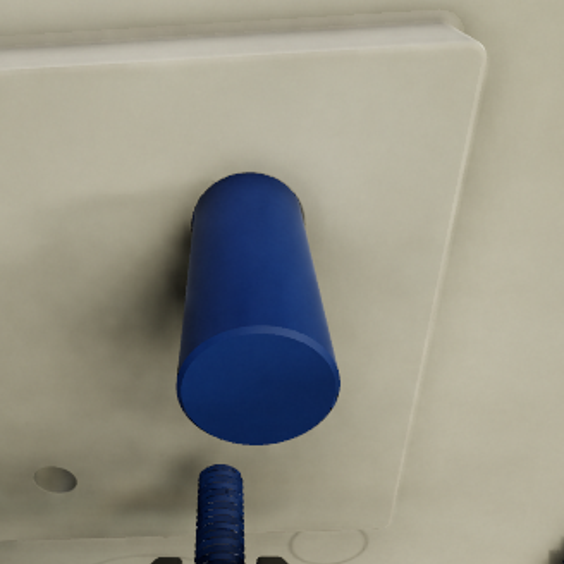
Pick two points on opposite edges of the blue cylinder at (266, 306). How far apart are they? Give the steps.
Actual size: about 1.5 cm
Opposite edges: (182, 326), (319, 294)
Size in the image = sqrt((319 - 182)^2 + (326 - 294)^2) = 141 px
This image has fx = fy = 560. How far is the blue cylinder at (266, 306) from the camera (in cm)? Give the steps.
Distance = focal length * actual size / size in the image = 560 * 1.5 / 141 = 6.0 cm
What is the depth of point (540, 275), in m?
0.10
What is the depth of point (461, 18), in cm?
7.9
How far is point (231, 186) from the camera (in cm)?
7.7
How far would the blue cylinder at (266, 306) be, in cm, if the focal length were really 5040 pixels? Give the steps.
Distance = focal length * actual size / size in the image = 5040 * 1.5 / 141 = 53.6 cm
